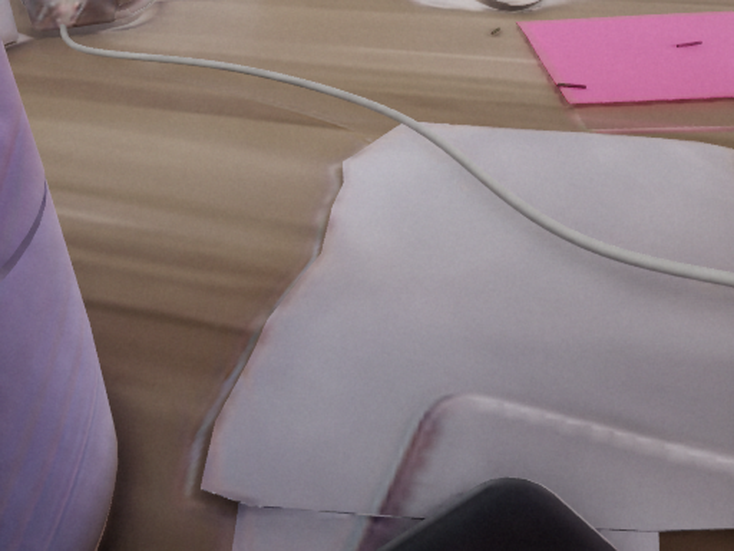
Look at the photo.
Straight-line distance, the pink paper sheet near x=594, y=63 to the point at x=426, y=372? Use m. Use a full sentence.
The vector from the pink paper sheet near x=594, y=63 to the point at x=426, y=372 has a length of 0.204 m.
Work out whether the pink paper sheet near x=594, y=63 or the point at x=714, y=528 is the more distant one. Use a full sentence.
Comparing the point at x=714, y=528 and the pink paper sheet near x=594, y=63, the more distant object is the pink paper sheet near x=594, y=63.
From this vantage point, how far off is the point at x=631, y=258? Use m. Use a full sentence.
The point at x=631, y=258 appears at a camera distance of 0.179 m.
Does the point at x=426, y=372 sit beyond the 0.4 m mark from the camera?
No.
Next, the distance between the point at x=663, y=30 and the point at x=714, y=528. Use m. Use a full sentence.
The estimated distance from the point at x=714, y=528 to the point at x=663, y=30 is 0.276 m.
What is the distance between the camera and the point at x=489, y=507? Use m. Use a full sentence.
Along the camera's viewing axis, the point at x=489, y=507 is 0.123 m out.
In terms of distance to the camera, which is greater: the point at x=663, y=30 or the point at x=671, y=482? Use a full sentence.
As for the point at x=663, y=30 and the point at x=671, y=482, the farther away is the point at x=663, y=30.
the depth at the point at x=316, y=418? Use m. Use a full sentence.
The z-distance from the camera to the point at x=316, y=418 is 0.146 m.
